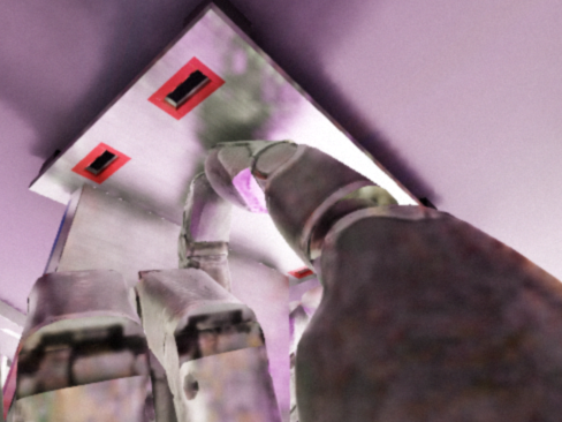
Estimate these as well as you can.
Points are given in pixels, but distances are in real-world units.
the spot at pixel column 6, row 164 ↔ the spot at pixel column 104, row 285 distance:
11.1 cm
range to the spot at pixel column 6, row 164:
15.1 cm
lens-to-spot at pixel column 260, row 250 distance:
17.9 cm
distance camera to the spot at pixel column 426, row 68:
11.4 cm
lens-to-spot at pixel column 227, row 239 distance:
13.3 cm
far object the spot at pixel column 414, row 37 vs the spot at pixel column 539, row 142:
The spot at pixel column 539, row 142
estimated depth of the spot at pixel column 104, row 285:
6.9 cm
